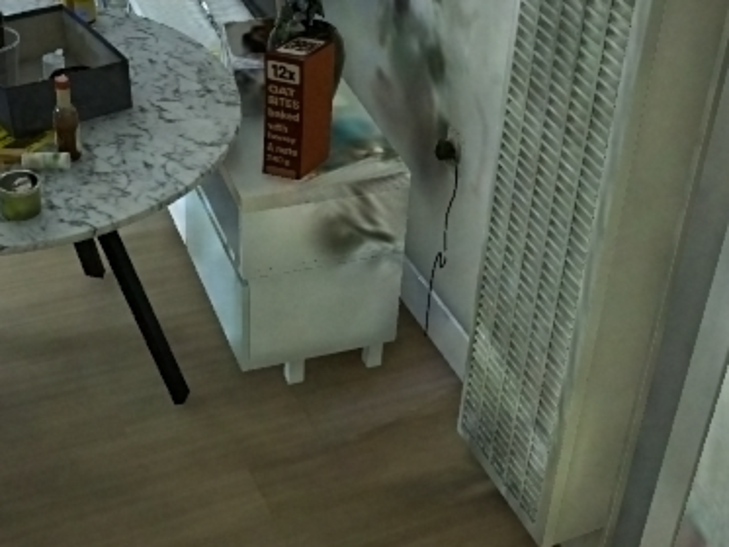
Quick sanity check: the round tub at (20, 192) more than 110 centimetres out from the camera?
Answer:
Yep
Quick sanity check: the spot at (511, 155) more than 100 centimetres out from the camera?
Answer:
Yep
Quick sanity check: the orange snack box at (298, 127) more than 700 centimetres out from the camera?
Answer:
Nope
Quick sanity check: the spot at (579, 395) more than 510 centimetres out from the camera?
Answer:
Nope
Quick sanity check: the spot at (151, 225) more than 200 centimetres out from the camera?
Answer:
Yep
